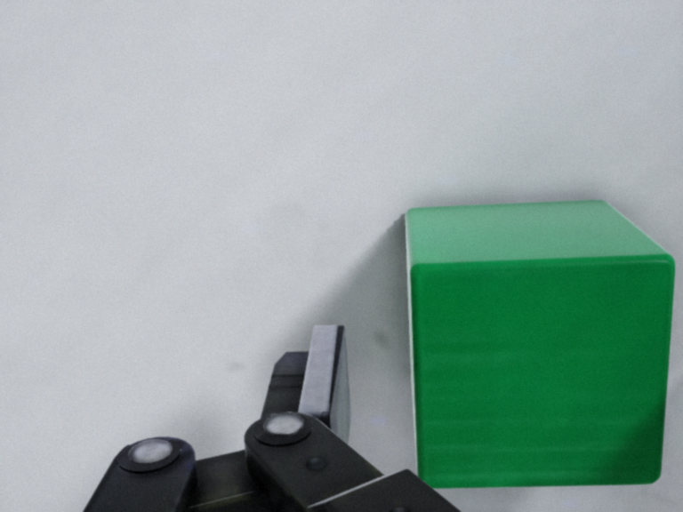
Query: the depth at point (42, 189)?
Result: 19.9 centimetres
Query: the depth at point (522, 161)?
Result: 19.0 centimetres
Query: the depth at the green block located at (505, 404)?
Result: 15.4 centimetres
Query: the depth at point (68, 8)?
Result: 18.5 centimetres
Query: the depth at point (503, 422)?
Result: 15.5 centimetres
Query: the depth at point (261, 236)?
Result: 19.9 centimetres
